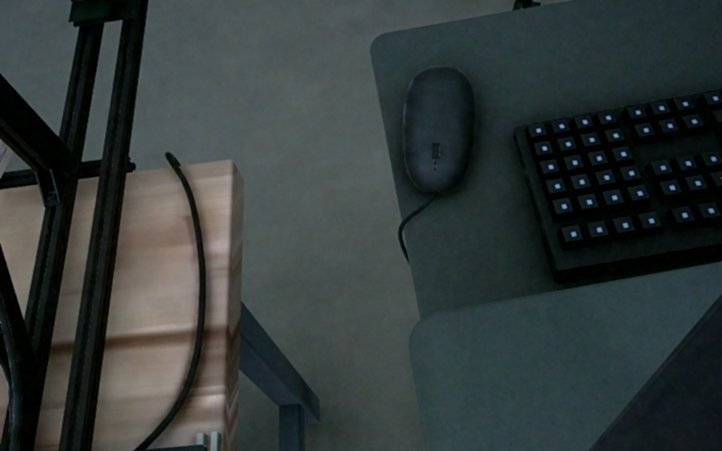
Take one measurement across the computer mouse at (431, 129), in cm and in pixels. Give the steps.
True span ≈ 6.0 cm
Opposite edges: (403, 129), (474, 129)
Span in pixels = 474 − 403 = 71 px
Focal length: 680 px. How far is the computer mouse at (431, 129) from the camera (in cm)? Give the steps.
Distance from the camera = focal length × true span ÷ span in pixels = 680 × 6.0 ÷ 71 = 57.5 cm
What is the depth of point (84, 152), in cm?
181.6
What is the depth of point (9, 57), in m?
2.03
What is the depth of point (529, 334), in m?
0.44
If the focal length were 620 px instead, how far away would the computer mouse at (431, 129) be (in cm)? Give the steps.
Distance from the camera = focal length × true span ÷ span in pixels = 620 × 6.0 ÷ 71 = 52.4 cm
